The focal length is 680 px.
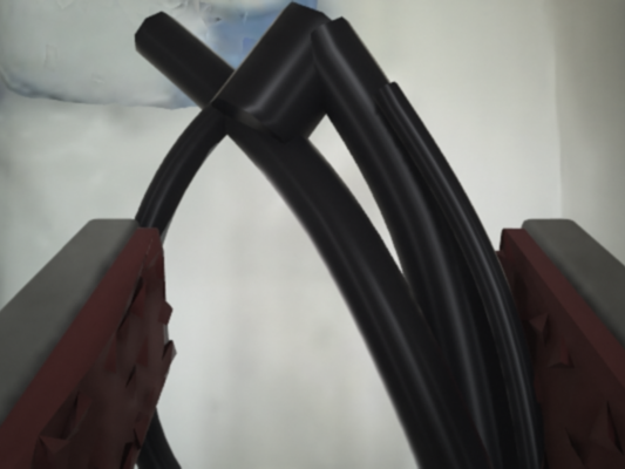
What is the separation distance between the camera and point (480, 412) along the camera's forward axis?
61mm

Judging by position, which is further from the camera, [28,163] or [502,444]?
[28,163]

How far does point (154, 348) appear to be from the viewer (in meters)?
0.065

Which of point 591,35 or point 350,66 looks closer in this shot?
point 350,66

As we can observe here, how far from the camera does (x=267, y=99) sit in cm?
6.5

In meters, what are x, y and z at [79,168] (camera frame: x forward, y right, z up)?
(0.190, -0.066, 0.019)

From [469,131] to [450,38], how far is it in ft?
0.091

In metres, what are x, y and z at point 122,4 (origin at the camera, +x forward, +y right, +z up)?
(0.183, -0.052, 0.063)

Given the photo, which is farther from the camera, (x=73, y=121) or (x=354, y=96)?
(x=73, y=121)

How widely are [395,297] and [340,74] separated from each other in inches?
0.88

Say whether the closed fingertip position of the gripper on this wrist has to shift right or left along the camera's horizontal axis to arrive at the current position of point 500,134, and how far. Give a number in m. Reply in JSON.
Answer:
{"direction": "right", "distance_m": 0.050}

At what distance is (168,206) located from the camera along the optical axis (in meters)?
0.072

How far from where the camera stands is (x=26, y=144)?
191mm

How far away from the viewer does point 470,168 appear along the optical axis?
0.619 ft

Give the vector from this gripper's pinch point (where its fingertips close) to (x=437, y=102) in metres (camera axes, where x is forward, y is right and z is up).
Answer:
(0.119, 0.034, 0.044)

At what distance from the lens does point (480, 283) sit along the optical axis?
0.193 ft

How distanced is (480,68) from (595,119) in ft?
0.113

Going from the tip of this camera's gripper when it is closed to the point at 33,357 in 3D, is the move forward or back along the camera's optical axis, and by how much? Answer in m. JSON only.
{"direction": "back", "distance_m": 0.028}

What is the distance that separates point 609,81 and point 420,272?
0.505 ft

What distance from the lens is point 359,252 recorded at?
0.061 meters

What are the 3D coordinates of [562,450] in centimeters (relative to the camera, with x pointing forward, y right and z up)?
(5.1, 1.9, -1.6)

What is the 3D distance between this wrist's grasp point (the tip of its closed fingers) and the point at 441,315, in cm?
1.4

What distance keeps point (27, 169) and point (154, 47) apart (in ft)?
0.431

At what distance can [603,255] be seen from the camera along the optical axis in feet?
0.198

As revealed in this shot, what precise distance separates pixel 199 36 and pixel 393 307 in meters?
0.146
